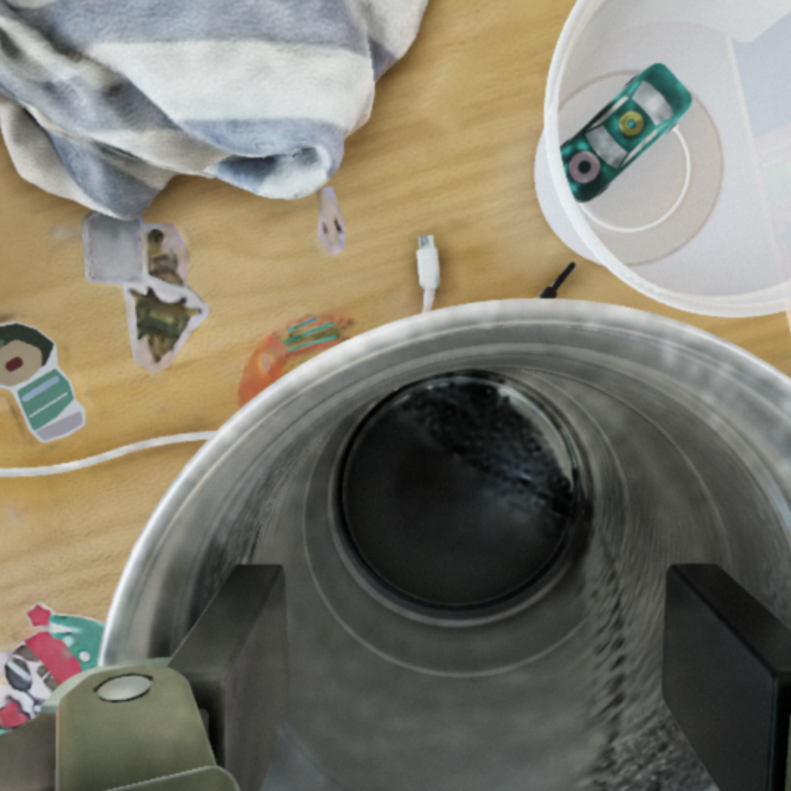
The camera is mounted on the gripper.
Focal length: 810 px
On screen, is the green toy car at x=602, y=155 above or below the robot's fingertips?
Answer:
In the picture, the green toy car at x=602, y=155 is above the robot's fingertips.
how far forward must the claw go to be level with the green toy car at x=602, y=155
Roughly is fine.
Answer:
Estimated 24 centimetres.
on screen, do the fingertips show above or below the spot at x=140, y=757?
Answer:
The fingertips appear above the spot at x=140, y=757 in the photo.
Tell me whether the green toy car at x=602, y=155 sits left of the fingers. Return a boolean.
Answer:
false
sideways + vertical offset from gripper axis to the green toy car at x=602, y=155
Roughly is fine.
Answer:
The gripper should go 7 centimetres right and 11 centimetres up.
